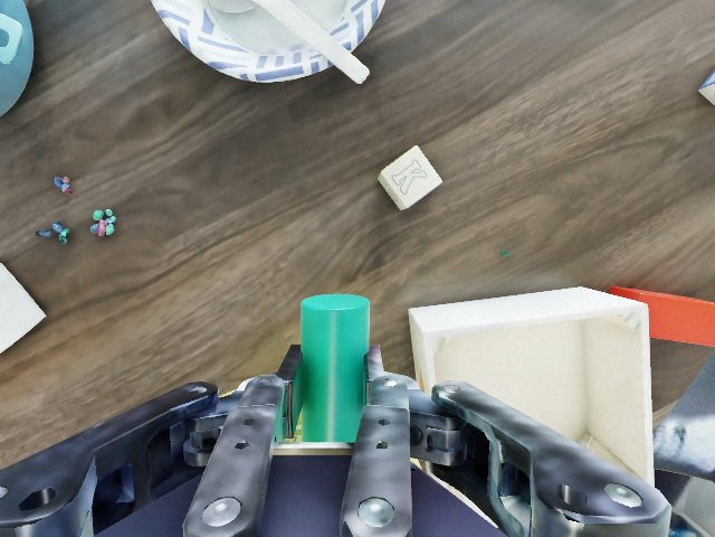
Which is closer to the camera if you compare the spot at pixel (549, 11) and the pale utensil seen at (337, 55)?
The pale utensil seen at (337, 55), by the look of it.
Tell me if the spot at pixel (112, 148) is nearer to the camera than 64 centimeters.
Yes.
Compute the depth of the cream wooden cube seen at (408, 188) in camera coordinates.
23.6 centimeters, roughly.
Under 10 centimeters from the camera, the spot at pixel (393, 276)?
No.
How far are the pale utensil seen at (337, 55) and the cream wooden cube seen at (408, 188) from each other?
Around 8.8 centimeters, point to point.
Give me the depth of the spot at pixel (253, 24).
Looks like 25.1 centimeters.
